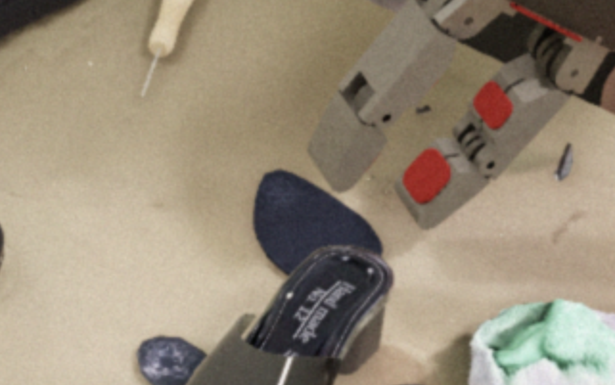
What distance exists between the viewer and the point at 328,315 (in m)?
1.97

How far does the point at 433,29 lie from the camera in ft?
6.46

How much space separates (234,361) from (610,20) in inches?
12.42

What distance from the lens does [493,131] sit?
6.736ft

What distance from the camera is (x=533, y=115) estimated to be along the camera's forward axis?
2052 mm

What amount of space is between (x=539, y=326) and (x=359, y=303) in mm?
121

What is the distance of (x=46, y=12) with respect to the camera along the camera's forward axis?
7.447ft

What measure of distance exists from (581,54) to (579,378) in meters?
0.20

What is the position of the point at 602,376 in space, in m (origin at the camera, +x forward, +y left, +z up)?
(2.003, -0.175, -0.109)

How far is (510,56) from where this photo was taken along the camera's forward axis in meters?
2.71

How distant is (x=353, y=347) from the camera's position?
200.0cm

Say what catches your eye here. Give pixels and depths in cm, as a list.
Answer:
- black heeled sandal (338, 330): 196.2 cm

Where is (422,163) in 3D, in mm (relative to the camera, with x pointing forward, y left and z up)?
(2077, -71, 18)

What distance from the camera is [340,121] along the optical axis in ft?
6.59
